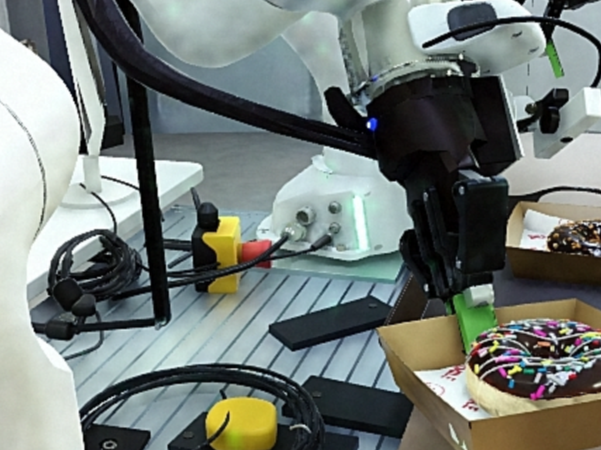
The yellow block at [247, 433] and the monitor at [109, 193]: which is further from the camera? The monitor
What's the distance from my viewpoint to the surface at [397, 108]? ~22.2 inches
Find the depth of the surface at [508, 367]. ~18.7 inches
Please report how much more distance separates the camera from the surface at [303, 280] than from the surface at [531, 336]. ~25.8 inches
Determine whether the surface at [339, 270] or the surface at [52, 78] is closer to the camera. The surface at [52, 78]
